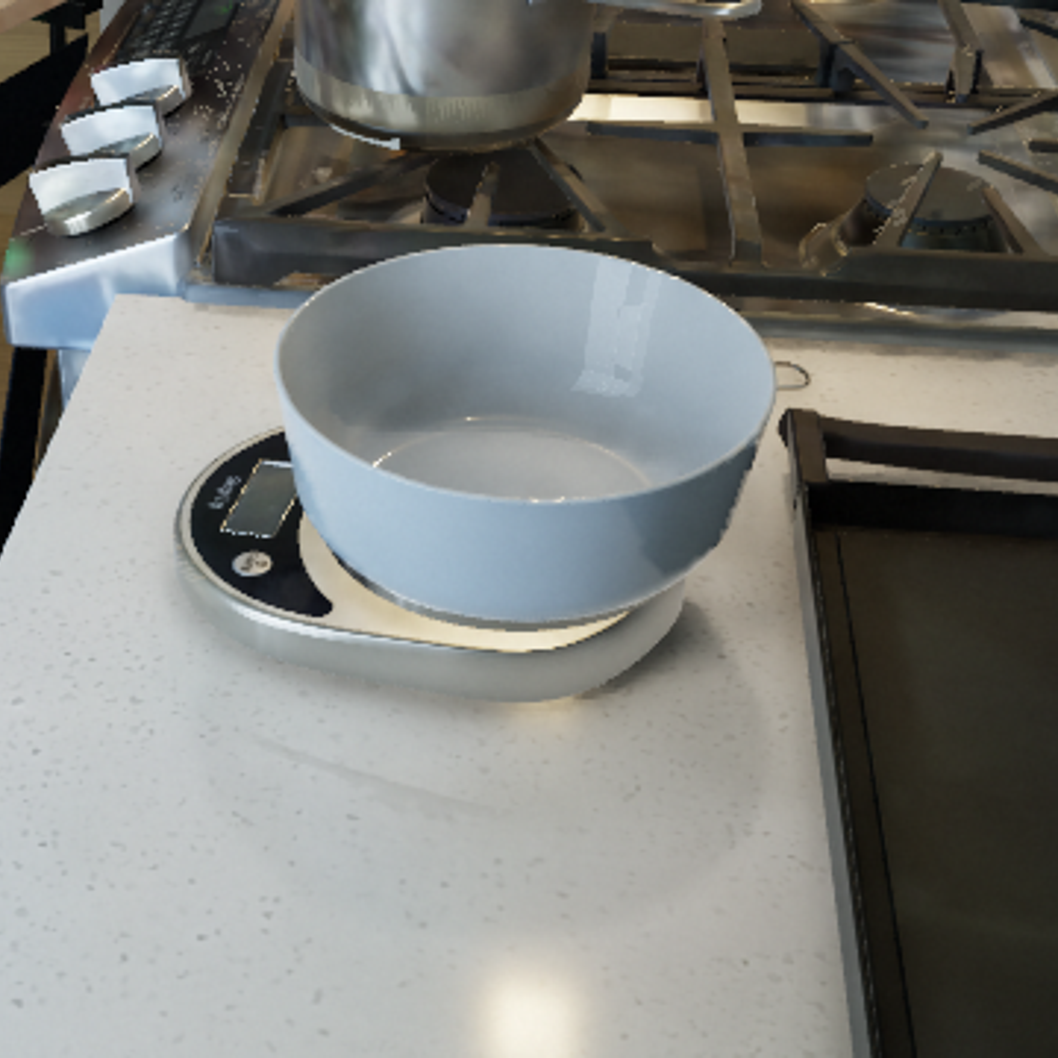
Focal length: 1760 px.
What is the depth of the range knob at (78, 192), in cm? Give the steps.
Real size ≈ 5.6 cm
Edges: (41, 208), (138, 168)
Size in pixels = √((138 - 41)² + (208 - 168)²) = 105 px
Depth = focal length · real size / size in pixels = 1760 · 5.6 / 105 = 93.9 cm
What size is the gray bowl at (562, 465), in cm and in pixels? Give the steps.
Real size ≈ 16.0 cm
Edges: (285, 433), (764, 433)
Size in pixels = 764 - 285 = 479 px
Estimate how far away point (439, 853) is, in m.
0.581
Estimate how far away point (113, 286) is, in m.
0.896
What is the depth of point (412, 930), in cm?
55.4
